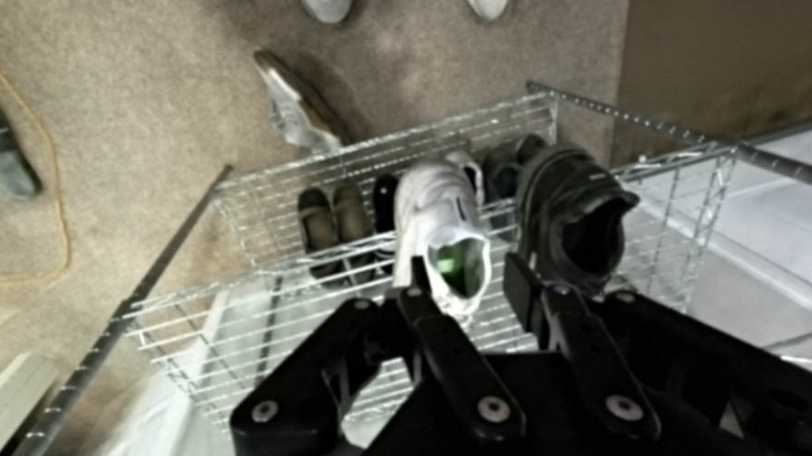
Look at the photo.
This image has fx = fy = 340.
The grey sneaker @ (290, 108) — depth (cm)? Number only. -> 80.9
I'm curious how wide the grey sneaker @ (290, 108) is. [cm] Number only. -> 13.5
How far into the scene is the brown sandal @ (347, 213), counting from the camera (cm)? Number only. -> 89.5
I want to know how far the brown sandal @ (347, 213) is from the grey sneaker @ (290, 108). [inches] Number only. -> 11.3
